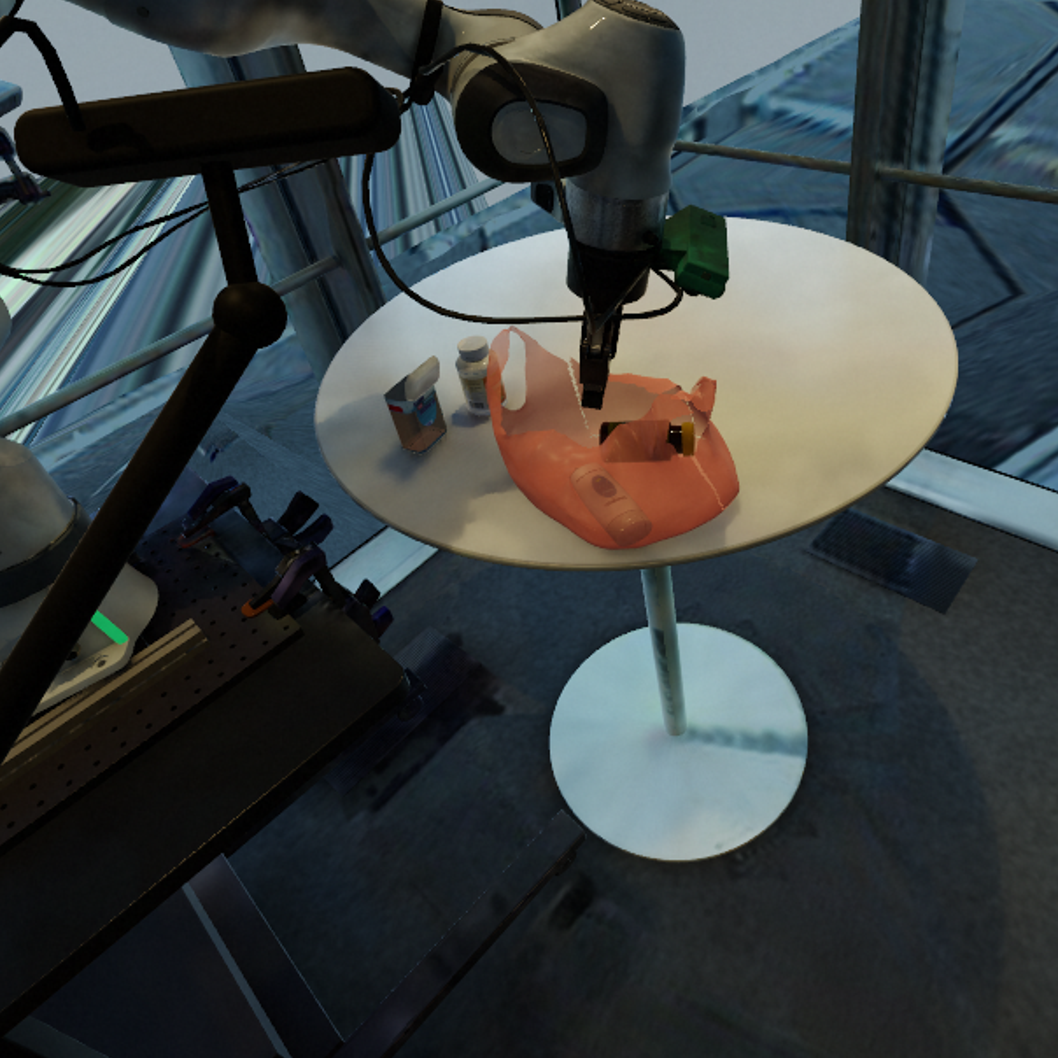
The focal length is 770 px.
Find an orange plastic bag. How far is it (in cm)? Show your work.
Pixel: (627, 468)
Edges: (492, 420), (739, 485)
Size in the image = √((739 − 492)² + (485 − 420)²) = 255 px
Physical size ≈ 27.1 cm
Distance from the camera = focal length × physical size ÷ size in the image = 770 × 27.1 ÷ 255 = 81.8 cm
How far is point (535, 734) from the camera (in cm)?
184.0
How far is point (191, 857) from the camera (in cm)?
67.8
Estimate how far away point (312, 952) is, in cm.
153.4
